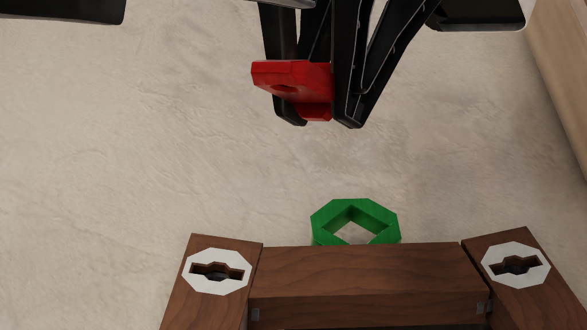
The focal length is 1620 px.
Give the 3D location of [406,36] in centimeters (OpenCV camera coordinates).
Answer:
(3.7, -4.2, 52.6)

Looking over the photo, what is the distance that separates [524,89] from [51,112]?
201 millimetres

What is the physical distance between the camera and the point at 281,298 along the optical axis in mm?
551

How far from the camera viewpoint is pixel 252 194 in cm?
63.0

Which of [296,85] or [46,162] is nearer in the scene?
[296,85]

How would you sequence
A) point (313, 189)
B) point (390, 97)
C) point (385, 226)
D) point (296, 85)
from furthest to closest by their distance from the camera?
point (390, 97) > point (313, 189) > point (385, 226) > point (296, 85)

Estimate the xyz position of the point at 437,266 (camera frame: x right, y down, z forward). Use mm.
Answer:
(50, 35, 567)

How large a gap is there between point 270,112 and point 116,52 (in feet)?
0.26

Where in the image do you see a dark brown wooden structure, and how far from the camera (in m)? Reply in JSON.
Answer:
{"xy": [452, 282], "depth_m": 0.560}

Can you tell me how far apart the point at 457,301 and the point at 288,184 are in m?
0.10

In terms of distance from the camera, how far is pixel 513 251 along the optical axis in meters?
0.57

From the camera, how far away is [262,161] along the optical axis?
64.6 centimetres

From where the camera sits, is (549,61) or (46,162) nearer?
(46,162)

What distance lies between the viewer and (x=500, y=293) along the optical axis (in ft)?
1.83

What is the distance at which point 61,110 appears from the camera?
0.67m

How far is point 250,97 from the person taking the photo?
680mm

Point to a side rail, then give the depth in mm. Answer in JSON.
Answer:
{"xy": [212, 302], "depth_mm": 547}

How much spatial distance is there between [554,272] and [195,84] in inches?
7.55

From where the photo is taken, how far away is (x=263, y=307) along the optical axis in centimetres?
55.4
